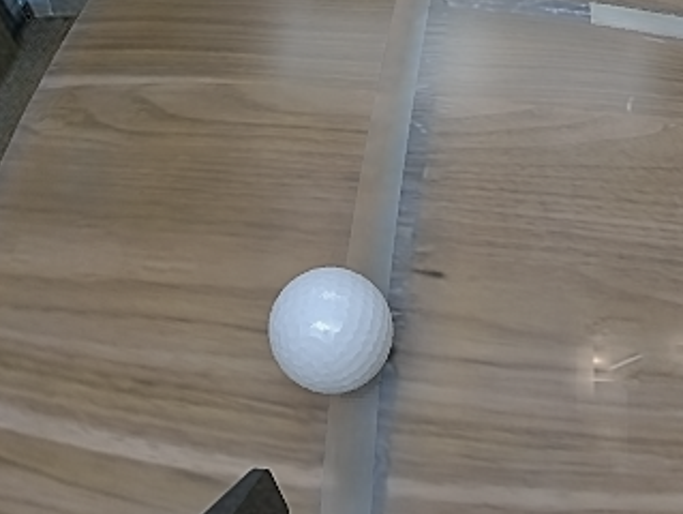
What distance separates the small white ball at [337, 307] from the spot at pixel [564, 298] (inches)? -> 3.6
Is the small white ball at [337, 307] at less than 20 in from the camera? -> yep
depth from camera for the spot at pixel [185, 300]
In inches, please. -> 9.8
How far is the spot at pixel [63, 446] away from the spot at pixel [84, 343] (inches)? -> 1.7
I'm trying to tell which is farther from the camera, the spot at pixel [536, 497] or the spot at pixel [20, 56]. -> spot at pixel [20, 56]
